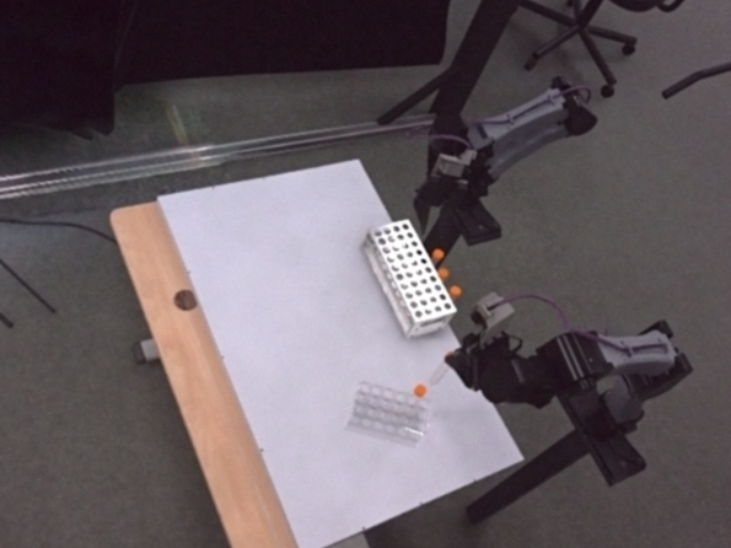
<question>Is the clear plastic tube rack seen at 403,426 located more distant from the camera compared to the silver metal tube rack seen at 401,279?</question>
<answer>No.</answer>
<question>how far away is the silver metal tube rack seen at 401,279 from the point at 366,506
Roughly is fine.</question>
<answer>Roughly 0.5 m in a straight line.</answer>
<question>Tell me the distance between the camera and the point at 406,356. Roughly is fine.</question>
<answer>About 1.6 m from the camera.</answer>
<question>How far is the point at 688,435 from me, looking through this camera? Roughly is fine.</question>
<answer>Estimated at 2.5 m.</answer>
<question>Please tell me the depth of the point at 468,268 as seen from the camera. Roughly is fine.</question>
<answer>Roughly 2.6 m from the viewpoint.</answer>
